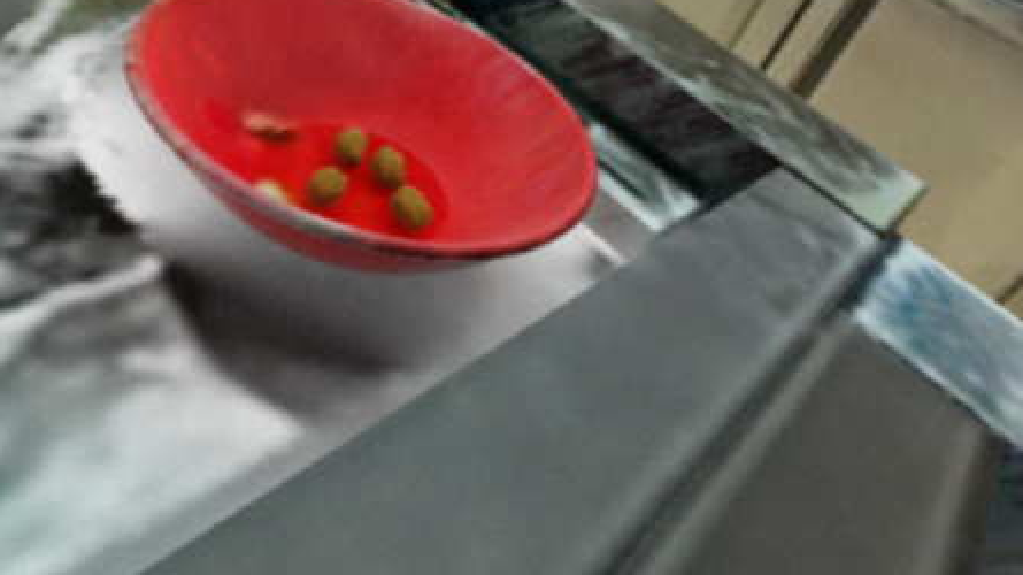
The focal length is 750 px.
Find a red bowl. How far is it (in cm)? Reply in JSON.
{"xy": [249, 40], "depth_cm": 26.2}
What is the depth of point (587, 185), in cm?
23.5
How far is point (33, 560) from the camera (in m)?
0.139
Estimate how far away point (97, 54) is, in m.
0.262
